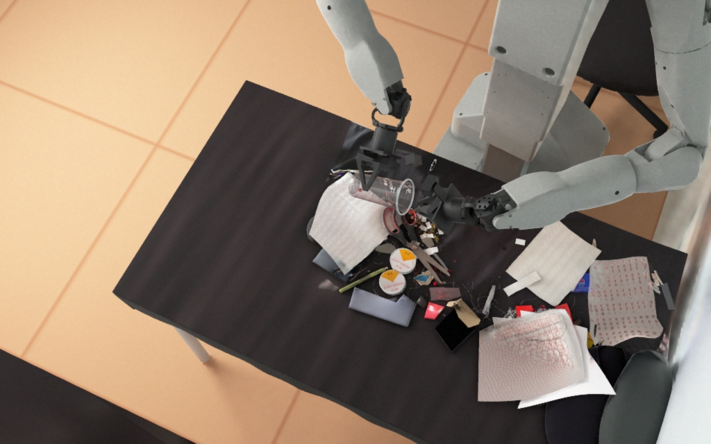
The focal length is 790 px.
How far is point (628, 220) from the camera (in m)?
2.798
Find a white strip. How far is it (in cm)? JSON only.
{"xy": [519, 286], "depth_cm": 191.9}
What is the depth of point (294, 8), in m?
3.231
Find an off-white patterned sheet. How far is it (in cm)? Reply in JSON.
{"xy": [359, 228], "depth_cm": 197.9}
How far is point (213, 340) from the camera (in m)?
1.892
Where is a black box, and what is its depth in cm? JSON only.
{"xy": [457, 329], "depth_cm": 186.4}
